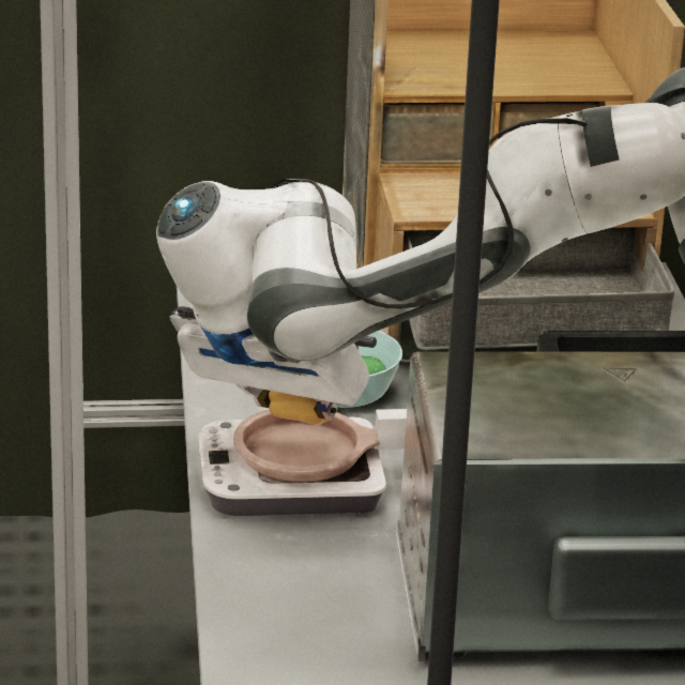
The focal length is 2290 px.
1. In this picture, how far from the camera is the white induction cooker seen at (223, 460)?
approximately 2.30 m
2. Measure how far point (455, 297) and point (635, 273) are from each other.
approximately 1.07 m
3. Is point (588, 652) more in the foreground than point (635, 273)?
yes
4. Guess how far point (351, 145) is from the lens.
approximately 2.76 m
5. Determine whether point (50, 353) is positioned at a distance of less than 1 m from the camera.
no
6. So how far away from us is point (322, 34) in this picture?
approximately 2.84 m
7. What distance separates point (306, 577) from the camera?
approximately 2.18 m
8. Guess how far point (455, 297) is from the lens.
approximately 1.54 m
